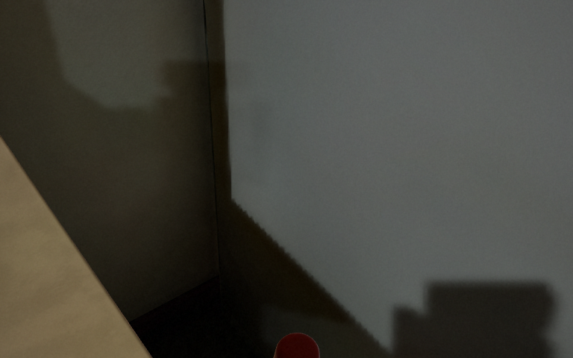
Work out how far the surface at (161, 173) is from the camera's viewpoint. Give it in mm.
From where the picture was taken, the surface at (161, 173) is about 909 millimetres away.
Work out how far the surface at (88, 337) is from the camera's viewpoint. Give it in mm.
The scene depth at the surface at (88, 337) is 248 millimetres.
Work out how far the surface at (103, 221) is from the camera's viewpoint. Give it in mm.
The surface at (103, 221) is at a depth of 890 millimetres.
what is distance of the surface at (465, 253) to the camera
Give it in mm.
From the lens, the surface at (465, 253) is about 566 millimetres away.
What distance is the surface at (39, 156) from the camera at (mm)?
The estimated depth of the surface at (39, 156) from the camera is 765 millimetres.
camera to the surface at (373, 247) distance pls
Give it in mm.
The surface at (373, 247) appears at a camera distance of 686 millimetres.
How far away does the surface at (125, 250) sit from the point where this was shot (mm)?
The surface at (125, 250) appears at a camera distance of 952 millimetres.
